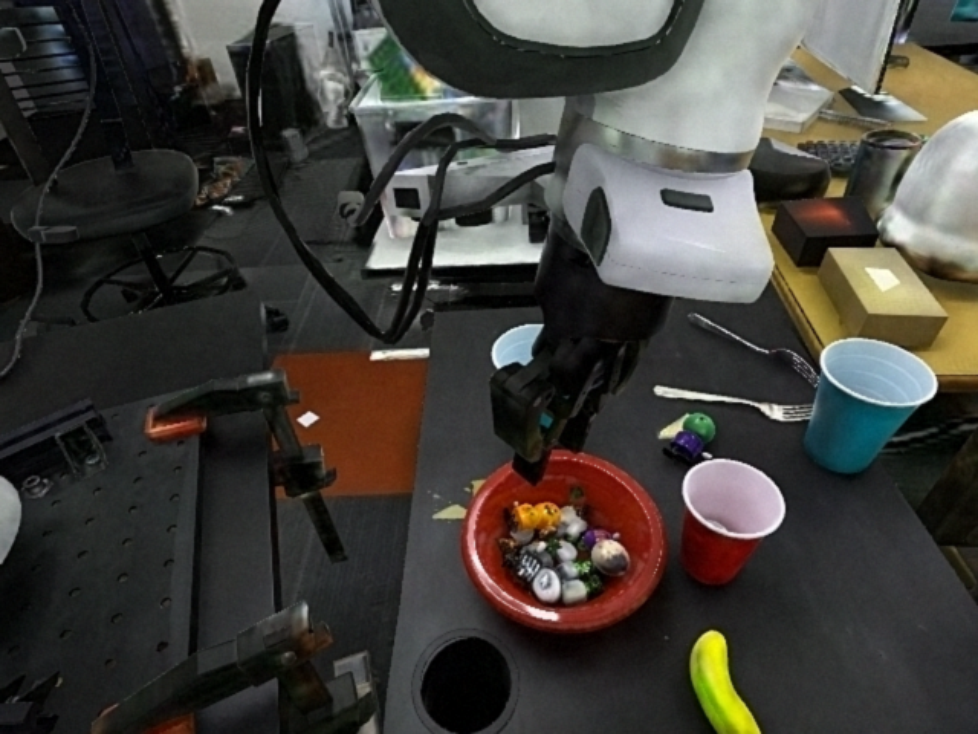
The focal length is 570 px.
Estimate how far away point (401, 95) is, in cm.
115.6
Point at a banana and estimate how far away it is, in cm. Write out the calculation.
Pixel: (708, 650)
Edge pixels: (697, 696), (731, 683)
Size in the image = √((731 - 697)² + (696 - 683)²) = 36 px
True size ≈ 2.7 cm
Depth = focal length · true size / size in the image = 570 · 2.7 / 36 = 42.8 cm
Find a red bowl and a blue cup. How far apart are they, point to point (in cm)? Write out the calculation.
Red bowl: pixel (641, 540), depth ≈ 50.7 cm
Blue cup: pixel (854, 421), depth ≈ 53.7 cm
Difference in the image plane ≈ 23.3 cm
Depth difference = 53.7 - 50.7 = 3.0 cm
Distance = √(difference in the image plane² + depth difference²) = √(23.3² + 3.0²) = 23.5 cm
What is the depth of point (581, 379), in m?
0.320
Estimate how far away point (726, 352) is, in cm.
74.8
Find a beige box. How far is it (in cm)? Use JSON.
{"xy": [913, 315], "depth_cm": 67.0}
